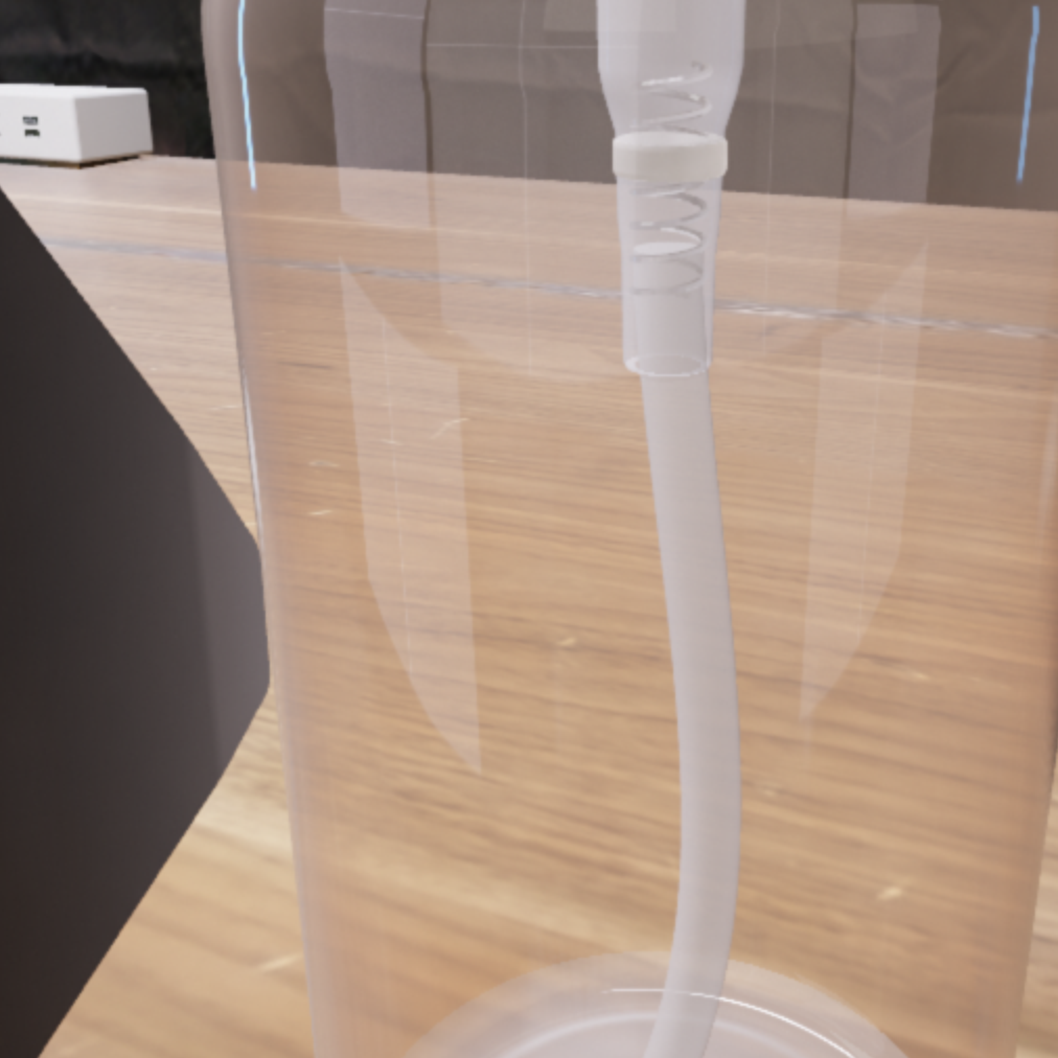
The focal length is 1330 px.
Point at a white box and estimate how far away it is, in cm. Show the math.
Position in the image: (107, 113)
Edges: (37, 167), (41, 86)
Size in the image = sqrt((41 - 37)**2 + (167 - 86)**2) = 81 px
Physical size ~ 5.6 cm
Depth = focal length * physical size / size in the image = 1330 * 5.6 / 81 = 92.0 cm
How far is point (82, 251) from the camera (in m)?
0.640
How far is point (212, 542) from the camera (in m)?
0.087
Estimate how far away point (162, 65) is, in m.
0.963
